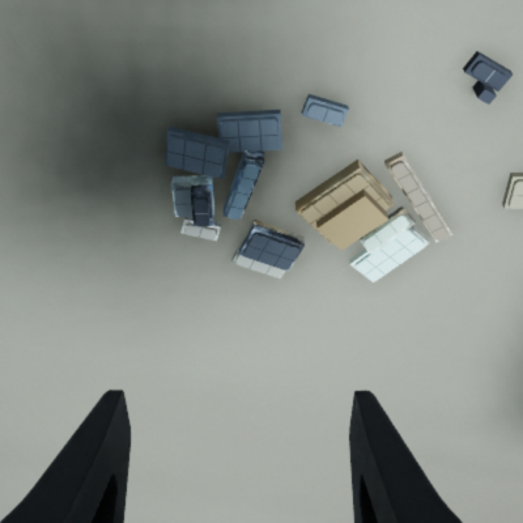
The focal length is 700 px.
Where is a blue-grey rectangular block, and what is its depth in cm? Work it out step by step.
Location: (246, 135)
Edges: (218, 133), (281, 129)
Span in the image = sqrt((281 - 218)**2 + (133 - 129)**2) = 63 px
Physical span ~ 2.3 cm
Distance = focal length * physical span / span in the image = 700 * 2.3 / 63 = 25.6 cm
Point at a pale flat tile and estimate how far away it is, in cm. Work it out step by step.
Location: (407, 238)
Edges: (360, 271), (420, 231)
Span in the image = sqrt((420 - 360)**2 + (271 - 231)**2) = 72 px
Physical span ~ 3.2 cm
Distance = focal length * physical span / span in the image = 700 * 3.2 / 72 = 31.1 cm
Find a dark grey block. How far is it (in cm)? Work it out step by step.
Location: (284, 247)
Edges: (244, 238), (297, 257)
Span in the image = sqrt((297 - 244)**2 + (257 - 238)**2) = 56 px
Physical span ~ 2.4 cm
Distance = focal length * physical span / span in the image = 700 * 2.4 / 56 = 30.0 cm
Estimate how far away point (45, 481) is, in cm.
10.4
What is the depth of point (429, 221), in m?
0.292
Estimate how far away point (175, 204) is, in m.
0.281
